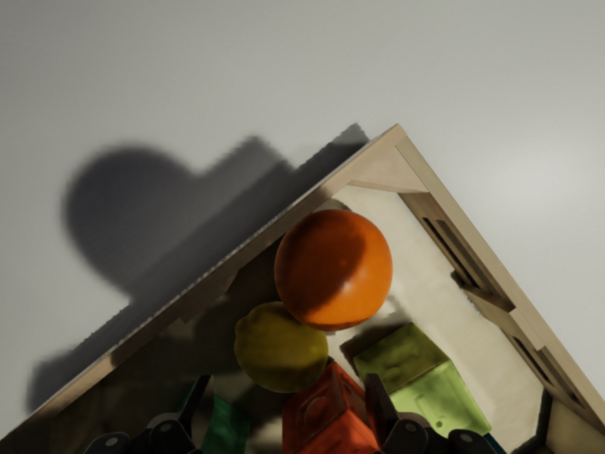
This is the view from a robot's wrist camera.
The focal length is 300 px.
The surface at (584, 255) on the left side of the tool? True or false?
False
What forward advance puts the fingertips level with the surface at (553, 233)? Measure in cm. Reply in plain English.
In the gripper's forward direction, the gap from the tips to the surface at (553, 233) measures 5.7cm.
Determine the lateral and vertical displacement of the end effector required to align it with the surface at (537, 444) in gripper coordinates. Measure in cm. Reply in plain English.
In the gripper frame, pointing the fingers straight at the surface at (537, 444) calls for a shift of 19.7cm to the right and 8.8cm down.
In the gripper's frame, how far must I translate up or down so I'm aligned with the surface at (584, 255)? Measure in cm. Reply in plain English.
For the arm to point straight at the surface at (584, 255), its up/down shift in the gripper's frame is 6.3cm up.
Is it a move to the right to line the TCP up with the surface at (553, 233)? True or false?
True
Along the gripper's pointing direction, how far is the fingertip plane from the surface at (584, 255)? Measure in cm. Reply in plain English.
The remaining forward travel before the fingers are even with the surface at (584, 255) is 5.8cm.
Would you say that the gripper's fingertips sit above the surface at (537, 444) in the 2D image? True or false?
True.
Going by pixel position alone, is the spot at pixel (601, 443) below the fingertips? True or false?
True.
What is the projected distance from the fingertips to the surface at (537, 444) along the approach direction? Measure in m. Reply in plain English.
The along-axis distance from the fingertips to the surface at (537, 444) works out to 0.055m.
